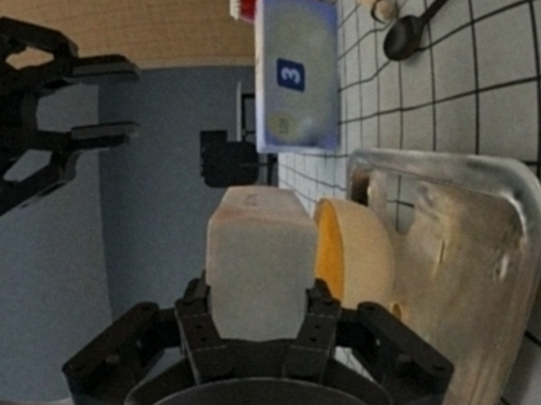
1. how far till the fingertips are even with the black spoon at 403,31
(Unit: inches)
2.9 in
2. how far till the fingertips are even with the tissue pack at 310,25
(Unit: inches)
10.1 in
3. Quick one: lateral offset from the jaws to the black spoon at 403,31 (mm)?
right by 106 mm
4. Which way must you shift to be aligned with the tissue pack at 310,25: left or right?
right
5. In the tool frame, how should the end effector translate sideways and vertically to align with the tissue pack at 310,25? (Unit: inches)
right by 2.5 in, up by 8.2 in
